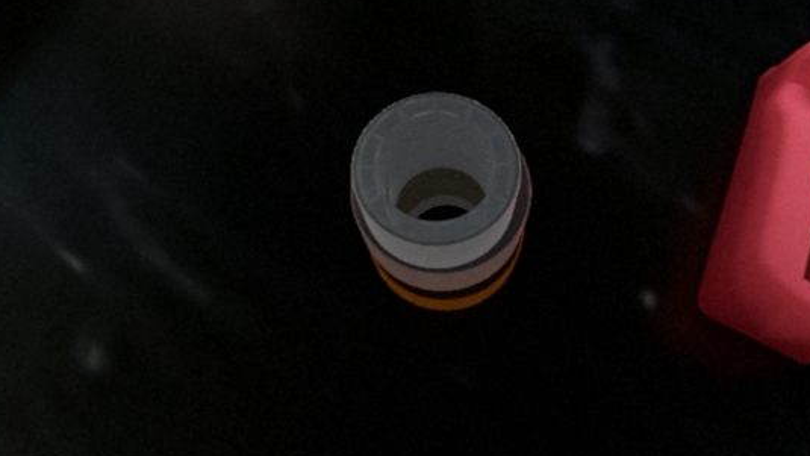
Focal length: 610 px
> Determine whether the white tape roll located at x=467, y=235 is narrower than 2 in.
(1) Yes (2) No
(1)
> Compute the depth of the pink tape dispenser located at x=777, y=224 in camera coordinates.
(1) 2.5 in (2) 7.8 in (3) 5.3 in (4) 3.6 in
(3)
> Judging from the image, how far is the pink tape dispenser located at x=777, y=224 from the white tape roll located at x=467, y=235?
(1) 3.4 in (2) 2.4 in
(1)
